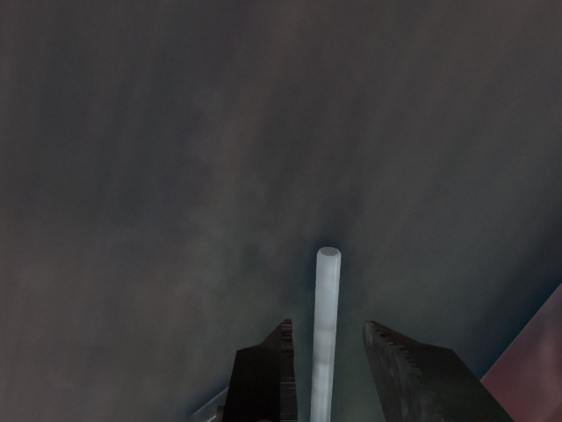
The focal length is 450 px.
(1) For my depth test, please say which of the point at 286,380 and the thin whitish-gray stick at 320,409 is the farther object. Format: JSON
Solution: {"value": "thin whitish-gray stick at 320,409"}
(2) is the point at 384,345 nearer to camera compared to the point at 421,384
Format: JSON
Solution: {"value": false}
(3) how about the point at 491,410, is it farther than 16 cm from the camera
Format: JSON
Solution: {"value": false}
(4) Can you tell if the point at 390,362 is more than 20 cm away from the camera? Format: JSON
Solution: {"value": false}
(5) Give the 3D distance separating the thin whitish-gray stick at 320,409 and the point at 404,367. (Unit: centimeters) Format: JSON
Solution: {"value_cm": 6.7}
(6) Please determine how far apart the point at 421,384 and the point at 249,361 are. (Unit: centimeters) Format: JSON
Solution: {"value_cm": 3.3}
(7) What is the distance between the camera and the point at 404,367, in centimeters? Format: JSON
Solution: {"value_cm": 8.7}
